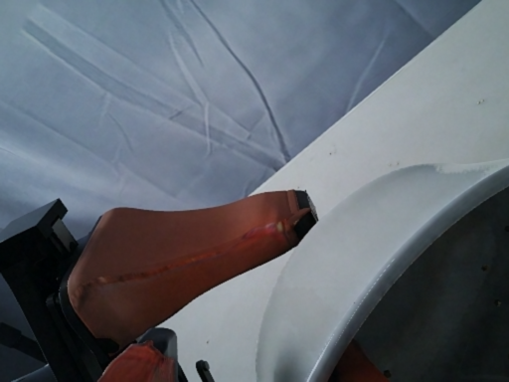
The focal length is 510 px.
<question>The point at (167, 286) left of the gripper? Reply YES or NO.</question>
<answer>YES</answer>
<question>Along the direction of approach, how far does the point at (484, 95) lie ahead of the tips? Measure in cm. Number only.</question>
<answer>26.0</answer>
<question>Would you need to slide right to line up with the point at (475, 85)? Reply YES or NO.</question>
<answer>YES</answer>
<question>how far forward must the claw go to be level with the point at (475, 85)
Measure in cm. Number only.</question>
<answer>27.6</answer>
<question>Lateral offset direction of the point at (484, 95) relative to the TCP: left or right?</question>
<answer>right</answer>
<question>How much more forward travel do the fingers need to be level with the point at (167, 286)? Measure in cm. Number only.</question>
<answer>2.8</answer>
